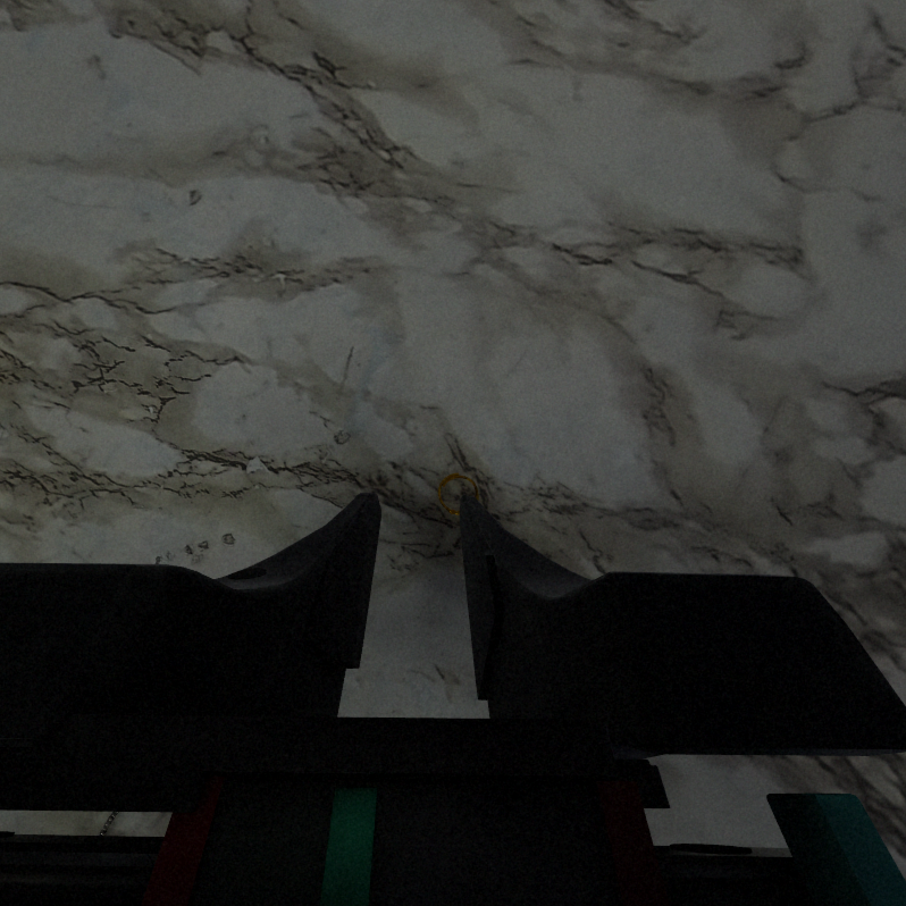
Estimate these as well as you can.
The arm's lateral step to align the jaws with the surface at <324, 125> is 0.050 metres to the left.
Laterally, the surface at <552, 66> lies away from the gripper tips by 0.064 metres to the right.
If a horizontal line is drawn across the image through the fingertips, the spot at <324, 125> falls above it.
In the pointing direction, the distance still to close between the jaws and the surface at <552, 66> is 0.175 metres.
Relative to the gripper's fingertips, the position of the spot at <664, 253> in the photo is higher.
